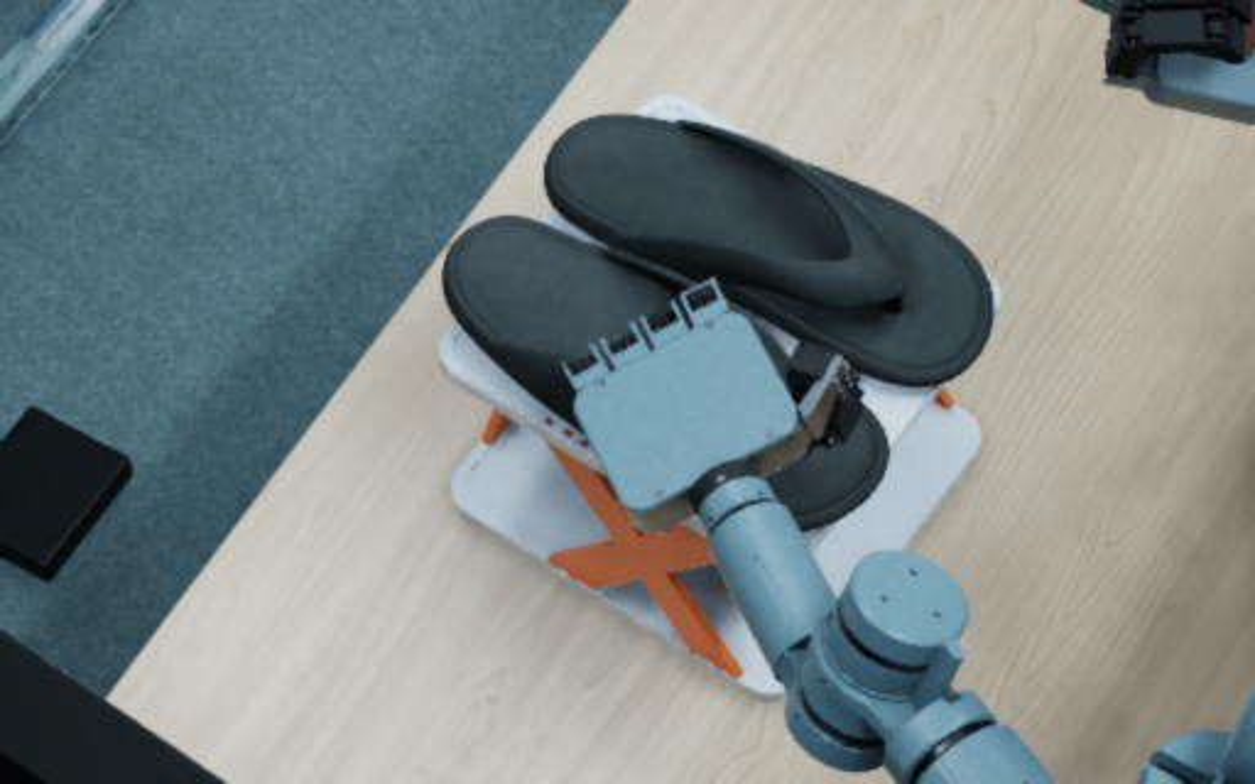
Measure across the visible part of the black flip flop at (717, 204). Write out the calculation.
Real size ≈ 28.8 cm
Endpoints: (568, 129), (987, 341)
Size in pixels = √((987 - 568)² + (341 - 129)²) = 470 px
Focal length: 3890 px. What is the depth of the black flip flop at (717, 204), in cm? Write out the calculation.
Distance from the camera = focal length × real size / size in pixels = 3890 × 28.8 / 470 = 238.4 cm
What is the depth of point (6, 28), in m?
3.388
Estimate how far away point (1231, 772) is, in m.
1.611
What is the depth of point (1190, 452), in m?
2.460
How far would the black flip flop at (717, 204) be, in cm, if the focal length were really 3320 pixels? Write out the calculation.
Distance from the camera = focal length × real size / size in pixels = 3320 × 28.8 / 470 = 203.4 cm
